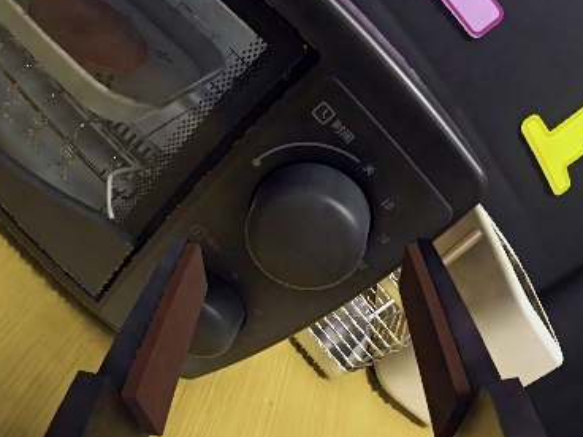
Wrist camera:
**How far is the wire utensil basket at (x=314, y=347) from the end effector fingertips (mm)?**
roughly 207 mm

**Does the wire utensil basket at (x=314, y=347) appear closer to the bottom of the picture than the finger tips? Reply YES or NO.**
YES

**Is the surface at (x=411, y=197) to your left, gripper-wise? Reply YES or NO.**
NO

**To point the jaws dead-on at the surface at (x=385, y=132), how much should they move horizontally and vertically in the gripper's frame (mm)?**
right by 23 mm, up by 29 mm

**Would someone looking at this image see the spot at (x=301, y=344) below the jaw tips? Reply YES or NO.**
YES

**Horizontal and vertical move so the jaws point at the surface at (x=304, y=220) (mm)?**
right by 1 mm, up by 9 mm

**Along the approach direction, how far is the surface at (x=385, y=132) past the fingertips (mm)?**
roughly 23 mm

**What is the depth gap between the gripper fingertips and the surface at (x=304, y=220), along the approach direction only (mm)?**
roughly 8 mm

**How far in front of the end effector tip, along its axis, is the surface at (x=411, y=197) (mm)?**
roughly 22 mm

